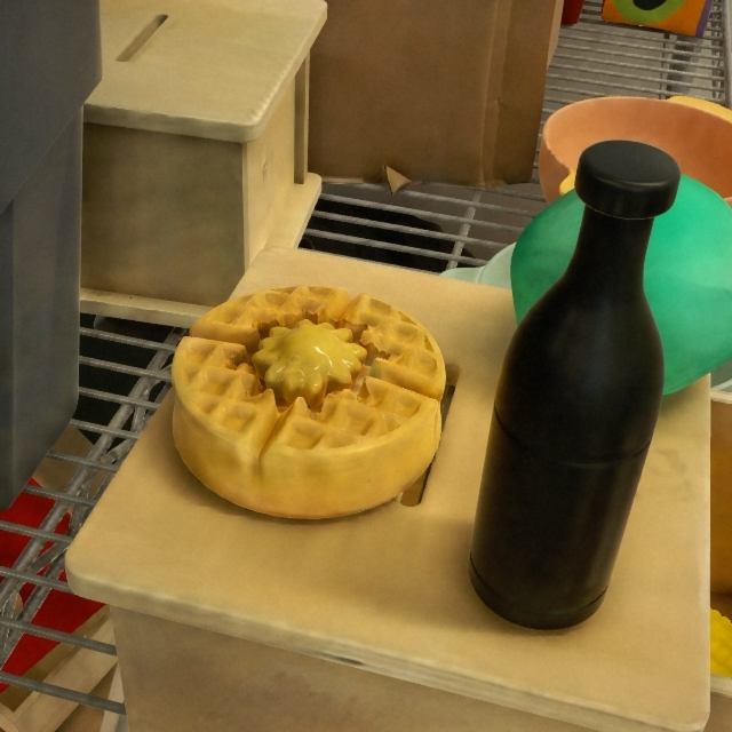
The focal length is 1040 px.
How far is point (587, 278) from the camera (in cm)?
18.7
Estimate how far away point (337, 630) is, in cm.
23.2
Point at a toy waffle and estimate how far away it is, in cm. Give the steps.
Pixel: (307, 437)
Edges: (175, 402), (440, 402)
Apparent size = 440 - 175 = 265 px
Physical size ≈ 6.6 cm
Depth = focal length × physical size / apparent size = 1040 × 6.6 / 265 = 25.9 cm
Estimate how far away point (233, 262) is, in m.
0.474
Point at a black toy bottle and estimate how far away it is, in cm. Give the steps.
Pixel: (606, 399)
Edges: (502, 365), (660, 404)
Apparent size = √((660 - 502)² + (404 - 365)²) = 163 px
Physical size ≈ 3.1 cm
Depth = focal length × physical size / apparent size = 1040 × 3.1 / 163 = 19.8 cm
